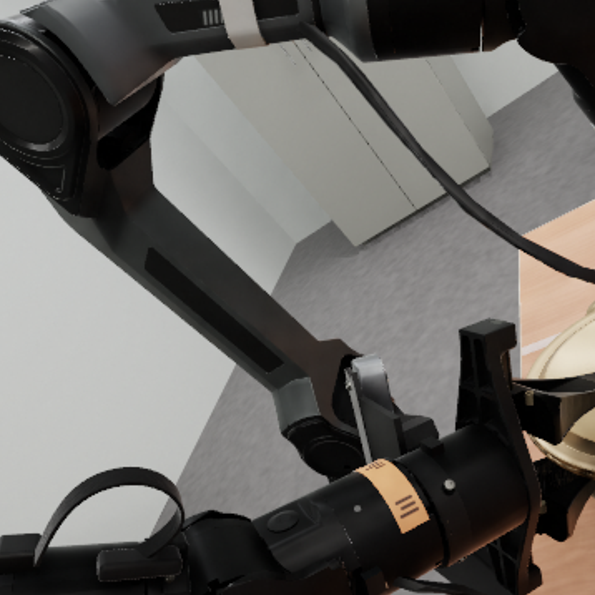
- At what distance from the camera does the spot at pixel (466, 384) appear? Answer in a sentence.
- The scene depth at the spot at pixel (466, 384) is 254 mm.
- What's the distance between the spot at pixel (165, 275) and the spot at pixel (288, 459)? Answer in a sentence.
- The segment joining the spot at pixel (165, 275) and the spot at pixel (288, 459) has a length of 1884 mm.
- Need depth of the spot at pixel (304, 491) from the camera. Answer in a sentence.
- Looking through the camera, the spot at pixel (304, 491) is about 1880 mm away.
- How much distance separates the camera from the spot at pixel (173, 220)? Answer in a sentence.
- The estimated depth of the spot at pixel (173, 220) from the camera is 375 mm.
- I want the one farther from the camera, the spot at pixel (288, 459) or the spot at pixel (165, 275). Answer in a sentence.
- In this photo, of the spot at pixel (288, 459) and the spot at pixel (165, 275), the more distant one is the spot at pixel (288, 459).
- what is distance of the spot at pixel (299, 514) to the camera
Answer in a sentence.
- The scene depth at the spot at pixel (299, 514) is 218 mm.
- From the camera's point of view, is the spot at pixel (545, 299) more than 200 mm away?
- Yes
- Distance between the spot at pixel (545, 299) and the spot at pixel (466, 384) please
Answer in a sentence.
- The actual distance between the spot at pixel (545, 299) and the spot at pixel (466, 384) is close to 338 mm.
